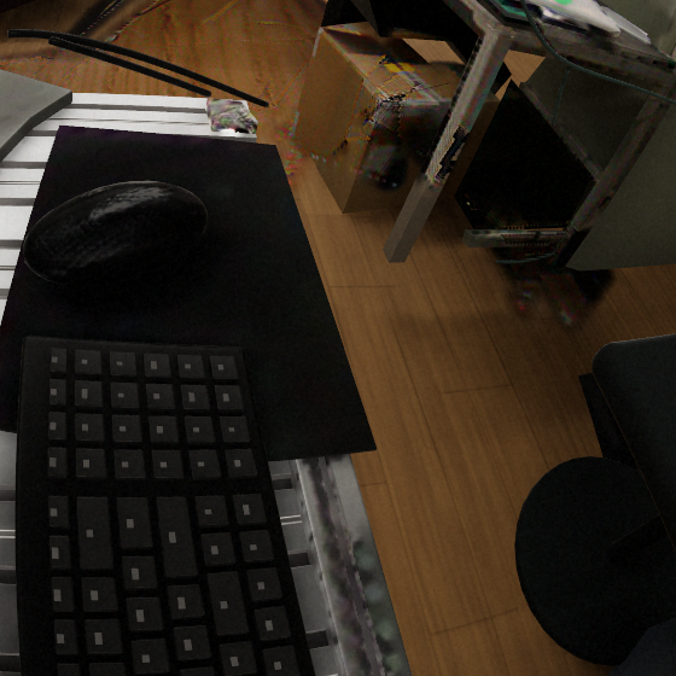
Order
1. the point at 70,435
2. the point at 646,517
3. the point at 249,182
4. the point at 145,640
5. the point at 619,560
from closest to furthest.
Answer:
the point at 145,640 < the point at 70,435 < the point at 249,182 < the point at 619,560 < the point at 646,517

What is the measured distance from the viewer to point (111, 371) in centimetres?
26.5

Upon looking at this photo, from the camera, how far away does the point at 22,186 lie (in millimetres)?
354

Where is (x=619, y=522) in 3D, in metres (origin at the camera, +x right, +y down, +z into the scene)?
(0.613, 0.419, 1.179)

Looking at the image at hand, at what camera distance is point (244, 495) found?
255 millimetres

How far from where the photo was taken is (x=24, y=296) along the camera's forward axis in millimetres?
301

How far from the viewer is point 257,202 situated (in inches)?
15.25

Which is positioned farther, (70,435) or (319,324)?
(319,324)

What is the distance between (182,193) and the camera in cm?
33.3

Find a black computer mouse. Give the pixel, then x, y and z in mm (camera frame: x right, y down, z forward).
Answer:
(106,245), at (-122, -47, 295)

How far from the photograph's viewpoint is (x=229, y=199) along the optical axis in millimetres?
383

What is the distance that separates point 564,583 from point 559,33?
3.372 ft

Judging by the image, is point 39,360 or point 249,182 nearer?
point 39,360

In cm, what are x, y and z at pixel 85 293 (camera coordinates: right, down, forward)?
(-14.1, -2.2, 31.2)

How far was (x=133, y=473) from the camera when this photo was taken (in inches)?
9.45

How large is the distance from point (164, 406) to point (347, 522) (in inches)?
3.96

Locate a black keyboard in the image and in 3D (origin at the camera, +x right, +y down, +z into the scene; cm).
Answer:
[213,646], at (-4.5, 12.3, 21.2)

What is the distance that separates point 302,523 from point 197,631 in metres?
0.082

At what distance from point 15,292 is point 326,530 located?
21.1 centimetres
